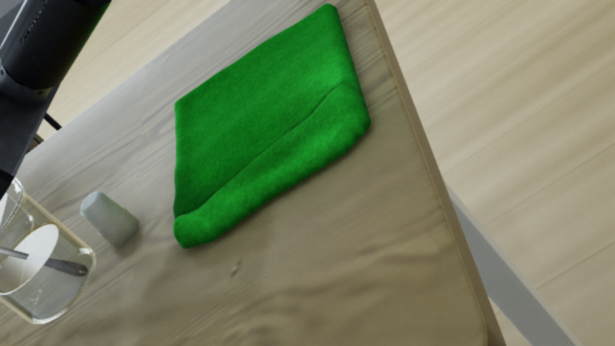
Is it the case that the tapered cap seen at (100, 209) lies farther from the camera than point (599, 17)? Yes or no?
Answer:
no
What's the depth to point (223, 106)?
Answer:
Its depth is about 81.7 cm.
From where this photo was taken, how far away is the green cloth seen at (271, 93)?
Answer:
The depth is 77.4 cm.
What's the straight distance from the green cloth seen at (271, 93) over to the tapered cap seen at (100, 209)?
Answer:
approx 15.7 cm
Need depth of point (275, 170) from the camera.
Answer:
Depth: 69.3 cm.
